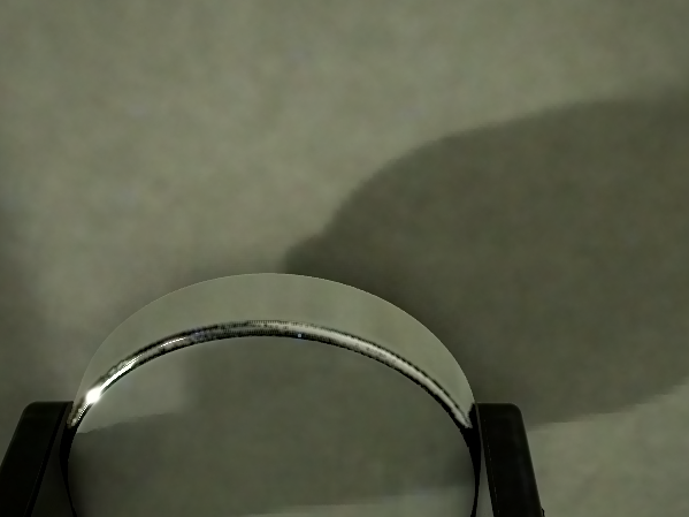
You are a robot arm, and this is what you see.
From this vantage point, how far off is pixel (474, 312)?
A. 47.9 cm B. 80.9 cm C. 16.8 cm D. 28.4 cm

C

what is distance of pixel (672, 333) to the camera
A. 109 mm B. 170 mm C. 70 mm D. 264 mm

B

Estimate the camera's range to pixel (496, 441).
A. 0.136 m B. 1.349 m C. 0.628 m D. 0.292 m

A

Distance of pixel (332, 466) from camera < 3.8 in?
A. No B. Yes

A

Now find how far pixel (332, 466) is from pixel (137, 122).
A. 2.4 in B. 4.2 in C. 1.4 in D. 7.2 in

A

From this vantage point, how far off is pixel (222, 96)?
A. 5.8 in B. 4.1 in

A

